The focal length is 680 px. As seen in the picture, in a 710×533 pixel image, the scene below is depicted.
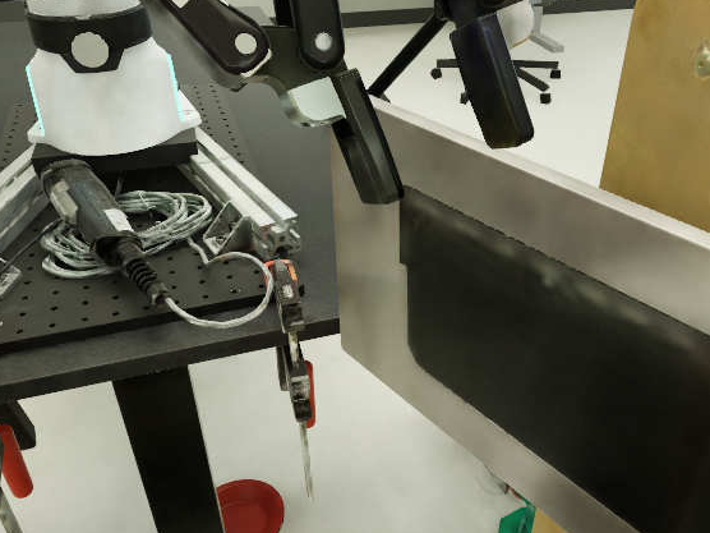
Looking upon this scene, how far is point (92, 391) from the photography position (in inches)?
61.78

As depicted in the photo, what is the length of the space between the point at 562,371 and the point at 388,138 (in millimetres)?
122

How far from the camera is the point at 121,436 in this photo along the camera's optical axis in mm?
1452

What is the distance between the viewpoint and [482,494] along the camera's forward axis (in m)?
1.289

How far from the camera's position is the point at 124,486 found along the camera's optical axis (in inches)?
52.90

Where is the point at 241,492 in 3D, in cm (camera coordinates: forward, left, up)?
(127.9, 20.9, -42.0)

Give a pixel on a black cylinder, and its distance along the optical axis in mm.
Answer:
[114,242], 624 mm

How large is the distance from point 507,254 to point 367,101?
10.6 cm

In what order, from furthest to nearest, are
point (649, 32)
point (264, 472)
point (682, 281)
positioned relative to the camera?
point (264, 472) → point (649, 32) → point (682, 281)

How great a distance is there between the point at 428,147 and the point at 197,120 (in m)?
0.594

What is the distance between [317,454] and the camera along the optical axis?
4.557ft

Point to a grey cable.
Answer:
(148,235)

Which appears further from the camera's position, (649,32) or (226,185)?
(226,185)

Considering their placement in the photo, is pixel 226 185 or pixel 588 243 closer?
pixel 588 243

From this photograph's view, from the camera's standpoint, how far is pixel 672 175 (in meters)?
0.280

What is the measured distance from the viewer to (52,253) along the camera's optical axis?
670 millimetres

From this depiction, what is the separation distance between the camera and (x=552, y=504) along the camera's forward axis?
0.973 feet

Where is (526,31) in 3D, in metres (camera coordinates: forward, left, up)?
(0.193, -0.049, 0.068)

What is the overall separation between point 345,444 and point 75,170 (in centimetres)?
87.2
